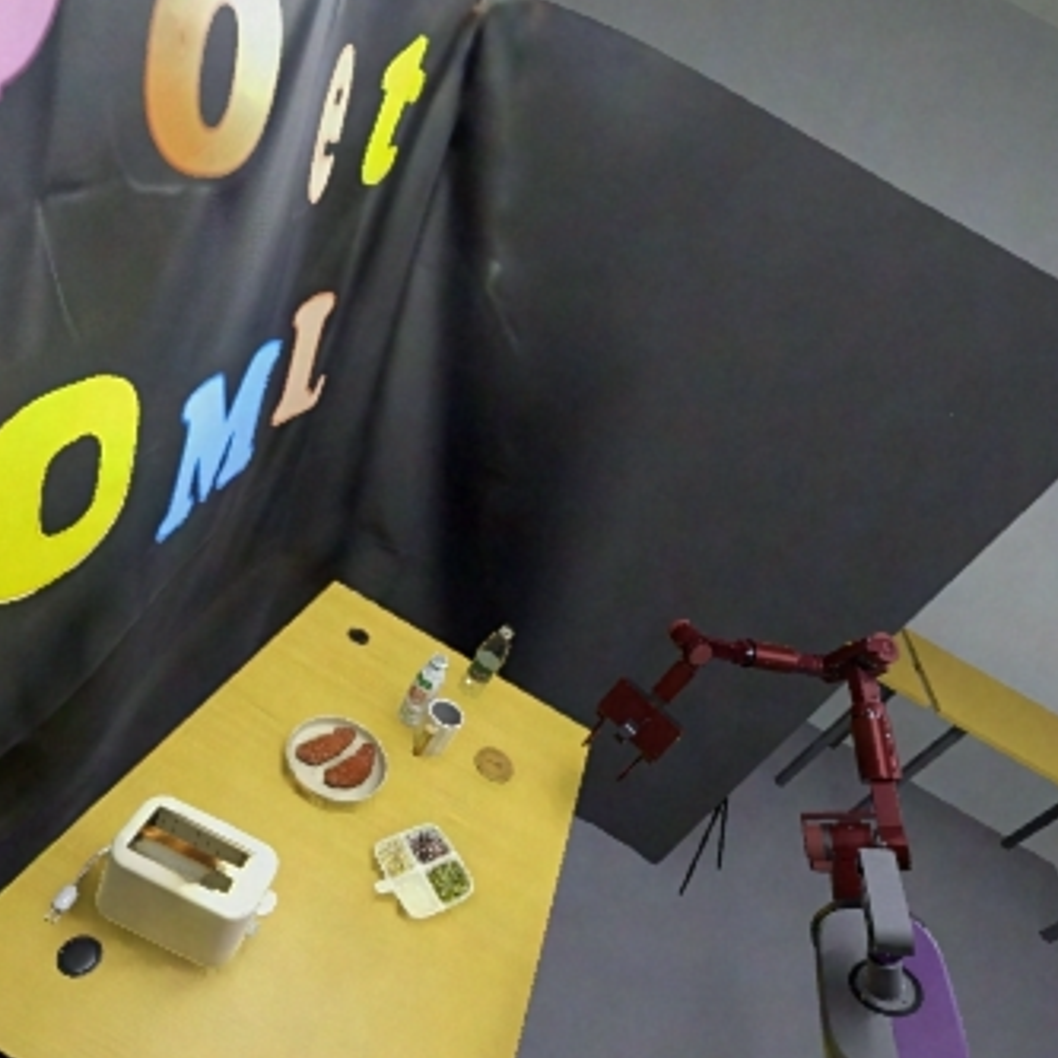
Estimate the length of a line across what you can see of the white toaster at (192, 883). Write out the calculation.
Physical size ≈ 22.2 cm
Edges: (111, 843), (253, 914)
Size in pixels = √((253 - 111)² + (914 - 843)²) = 159 px
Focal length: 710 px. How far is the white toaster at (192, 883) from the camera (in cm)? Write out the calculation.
Distance = focal length · physical size / size in pixels = 710 · 22.2 / 159 = 99.1 cm
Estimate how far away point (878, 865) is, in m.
0.954
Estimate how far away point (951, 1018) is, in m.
0.939
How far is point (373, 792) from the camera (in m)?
1.408
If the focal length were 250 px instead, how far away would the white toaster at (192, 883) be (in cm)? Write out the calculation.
Distance = focal length · physical size / size in pixels = 250 · 22.2 / 159 = 34.9 cm
